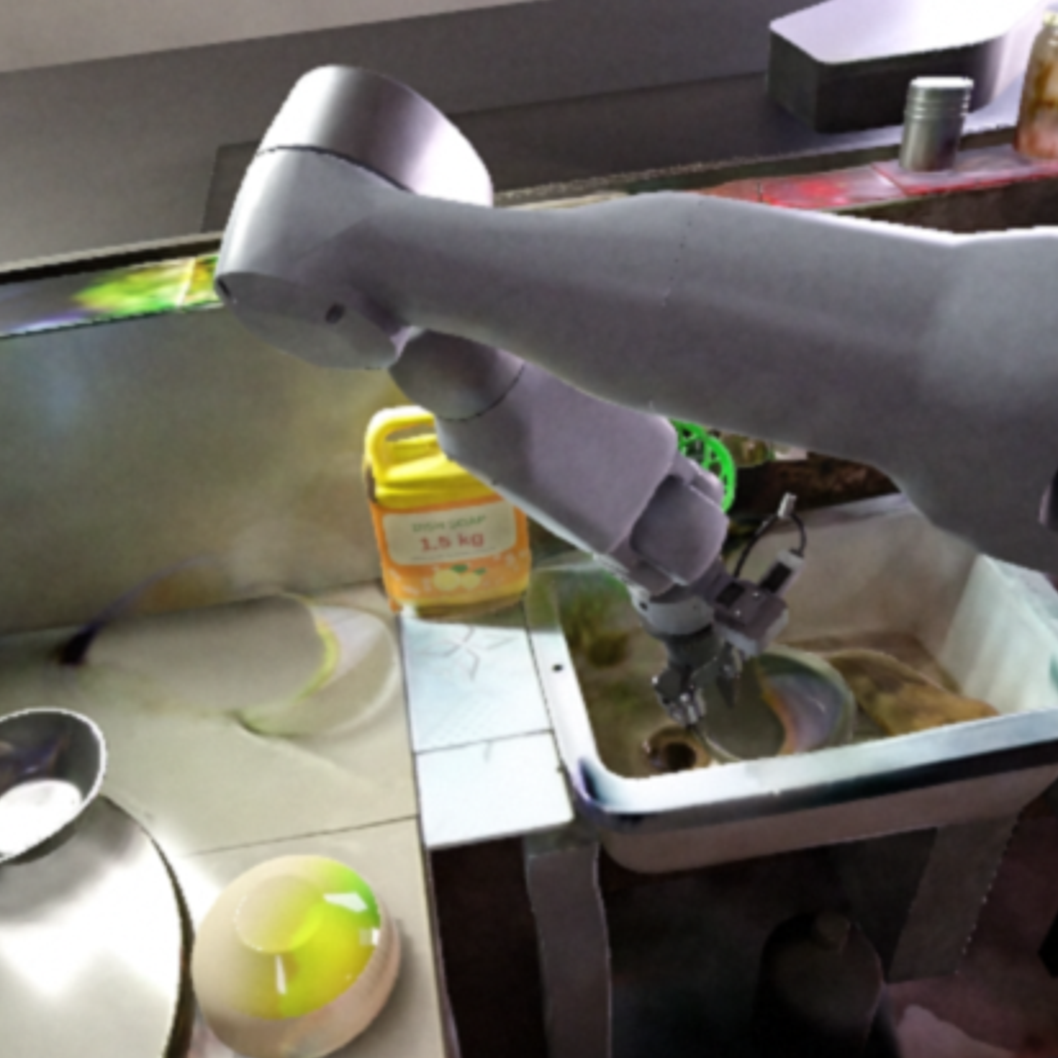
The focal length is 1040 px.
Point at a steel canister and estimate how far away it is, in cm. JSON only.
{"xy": [923, 137], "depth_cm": 96.4}
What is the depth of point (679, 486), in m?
0.711
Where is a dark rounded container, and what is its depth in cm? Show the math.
Location: (805, 1015)
Endpoints: (755, 986), (875, 1007)
Apparent size = sqrt((875 - 755)^2 + (1007 - 986)^2) = 122 px
True size ≈ 14.4 cm
Depth = focal length * true size / apparent size = 1040 * 14.4 / 122 = 122.8 cm
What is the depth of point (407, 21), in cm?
176.9
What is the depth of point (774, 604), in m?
0.759
